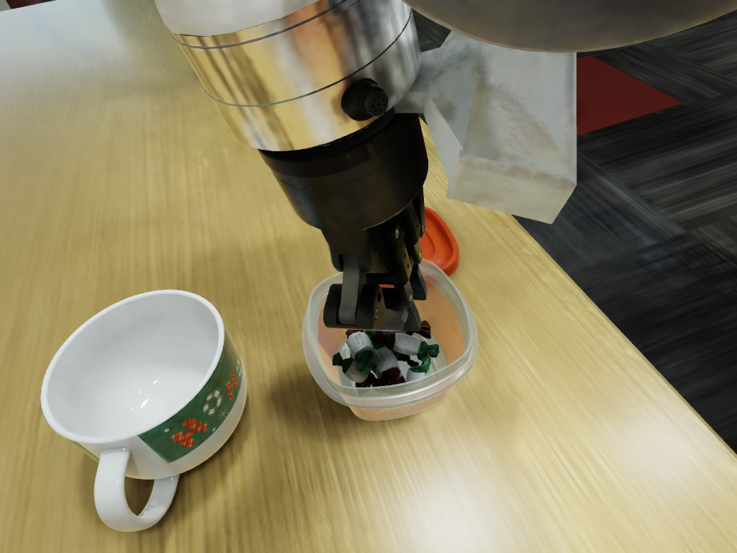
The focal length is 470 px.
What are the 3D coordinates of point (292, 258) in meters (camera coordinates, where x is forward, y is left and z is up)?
(0.495, 0.080, 0.019)

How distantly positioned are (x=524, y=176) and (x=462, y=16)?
7.5 centimetres

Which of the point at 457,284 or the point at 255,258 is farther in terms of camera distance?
the point at 255,258

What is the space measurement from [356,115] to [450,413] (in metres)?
0.257

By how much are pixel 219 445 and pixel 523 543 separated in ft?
0.688

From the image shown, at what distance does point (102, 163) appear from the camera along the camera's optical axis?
0.684 m

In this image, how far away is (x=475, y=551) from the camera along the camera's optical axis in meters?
0.289

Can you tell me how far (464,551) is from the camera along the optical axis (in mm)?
290

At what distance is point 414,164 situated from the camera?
0.698 ft

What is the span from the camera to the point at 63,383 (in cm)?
32.1

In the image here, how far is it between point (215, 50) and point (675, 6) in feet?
0.428

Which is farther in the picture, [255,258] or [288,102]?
[255,258]

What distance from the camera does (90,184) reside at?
645 mm

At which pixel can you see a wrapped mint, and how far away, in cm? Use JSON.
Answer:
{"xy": [407, 345], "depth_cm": 36.4}

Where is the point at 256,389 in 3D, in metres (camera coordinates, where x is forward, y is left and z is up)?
(0.387, 0.092, -0.094)

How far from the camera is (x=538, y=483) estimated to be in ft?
1.026

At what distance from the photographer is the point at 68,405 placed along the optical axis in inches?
12.52

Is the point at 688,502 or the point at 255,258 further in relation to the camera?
the point at 255,258
